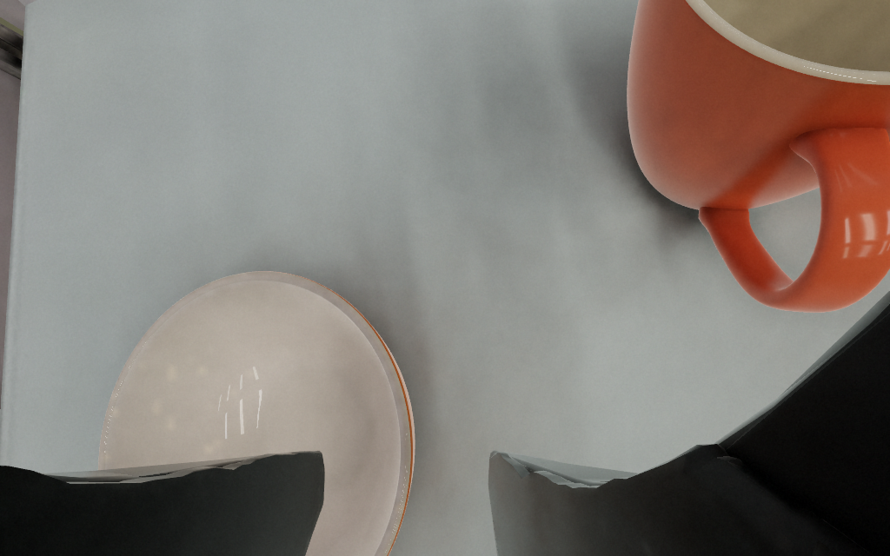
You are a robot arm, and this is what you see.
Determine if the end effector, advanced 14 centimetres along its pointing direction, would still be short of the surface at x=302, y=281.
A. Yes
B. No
B
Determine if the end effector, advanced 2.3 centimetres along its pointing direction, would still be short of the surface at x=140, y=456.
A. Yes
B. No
A
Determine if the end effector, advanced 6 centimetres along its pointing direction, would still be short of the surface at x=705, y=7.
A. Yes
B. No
B
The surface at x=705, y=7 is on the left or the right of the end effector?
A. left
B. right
B
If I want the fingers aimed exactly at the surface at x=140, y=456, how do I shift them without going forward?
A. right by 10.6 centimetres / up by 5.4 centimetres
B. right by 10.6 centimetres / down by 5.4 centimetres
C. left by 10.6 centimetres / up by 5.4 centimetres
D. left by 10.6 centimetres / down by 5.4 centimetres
D
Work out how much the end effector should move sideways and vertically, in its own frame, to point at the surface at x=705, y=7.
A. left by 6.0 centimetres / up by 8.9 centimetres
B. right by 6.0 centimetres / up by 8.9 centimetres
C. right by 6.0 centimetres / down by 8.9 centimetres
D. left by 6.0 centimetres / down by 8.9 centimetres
B
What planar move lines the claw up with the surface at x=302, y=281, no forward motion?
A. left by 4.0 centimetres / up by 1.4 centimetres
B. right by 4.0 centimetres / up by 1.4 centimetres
A
